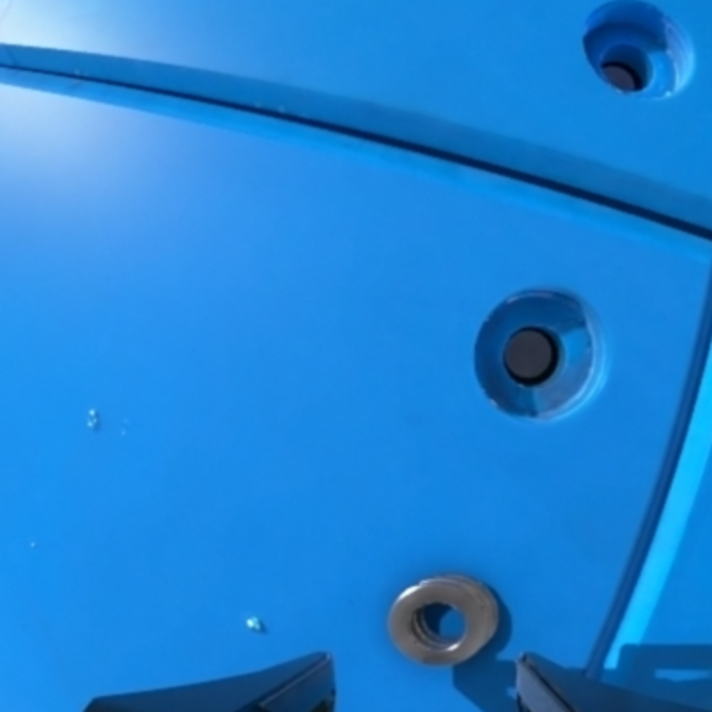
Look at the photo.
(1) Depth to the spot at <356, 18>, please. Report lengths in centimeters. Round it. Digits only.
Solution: 17
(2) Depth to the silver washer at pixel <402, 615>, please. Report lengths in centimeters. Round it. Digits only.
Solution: 16
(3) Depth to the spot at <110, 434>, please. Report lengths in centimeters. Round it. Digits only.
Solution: 19
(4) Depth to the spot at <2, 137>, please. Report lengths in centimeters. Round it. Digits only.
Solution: 20
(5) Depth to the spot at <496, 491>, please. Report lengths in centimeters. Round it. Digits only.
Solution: 17
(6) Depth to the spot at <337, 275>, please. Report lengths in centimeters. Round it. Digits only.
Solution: 17
